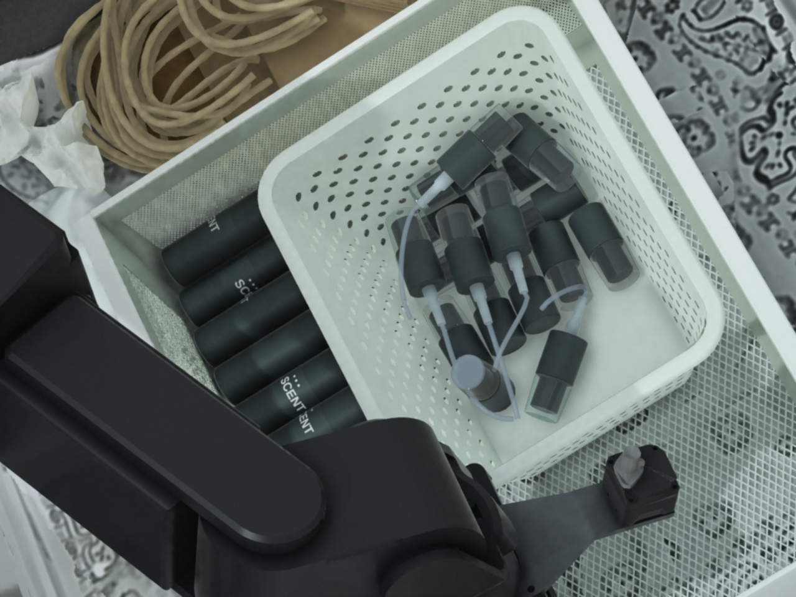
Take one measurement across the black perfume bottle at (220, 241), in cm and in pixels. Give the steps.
Actual size ≈ 2.3 cm
Opposite edges: (207, 220), (231, 258)
Size in the image = sqrt((231 - 207)^2 + (258 - 220)^2) = 45 px
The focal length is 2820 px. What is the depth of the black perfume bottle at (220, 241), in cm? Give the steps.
Depth = focal length * actual size / size in the image = 2820 * 2.3 / 45 = 144.1 cm
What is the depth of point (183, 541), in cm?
114.8
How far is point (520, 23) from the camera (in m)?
1.371
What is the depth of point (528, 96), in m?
1.414
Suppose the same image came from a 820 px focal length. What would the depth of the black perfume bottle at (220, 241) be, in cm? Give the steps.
Depth = focal length * actual size / size in the image = 820 * 2.3 / 45 = 41.9 cm
